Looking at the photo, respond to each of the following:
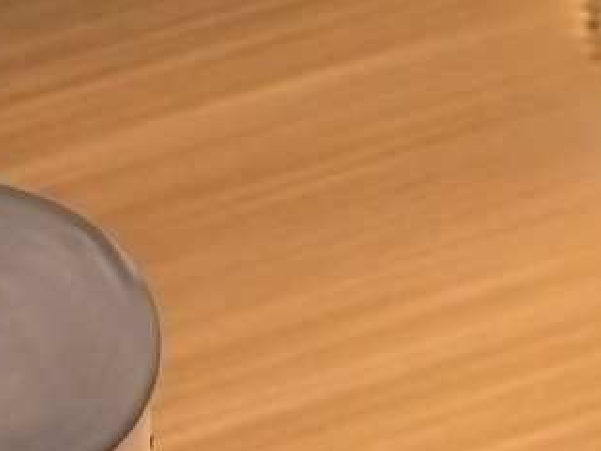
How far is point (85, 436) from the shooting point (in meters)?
0.430

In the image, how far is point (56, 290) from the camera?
44.4cm

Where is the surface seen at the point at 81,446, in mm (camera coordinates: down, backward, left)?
(21, -429, 21)

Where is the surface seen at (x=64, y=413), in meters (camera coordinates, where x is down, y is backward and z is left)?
(0.018, -0.432, 0.023)

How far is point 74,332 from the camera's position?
1.442 feet

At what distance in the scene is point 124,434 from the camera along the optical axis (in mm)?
432

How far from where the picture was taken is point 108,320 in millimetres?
441

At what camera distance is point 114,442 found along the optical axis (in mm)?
431

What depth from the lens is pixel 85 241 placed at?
1.473 ft

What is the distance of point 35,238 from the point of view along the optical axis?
0.449 m

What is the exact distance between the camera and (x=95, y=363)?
1.433 ft
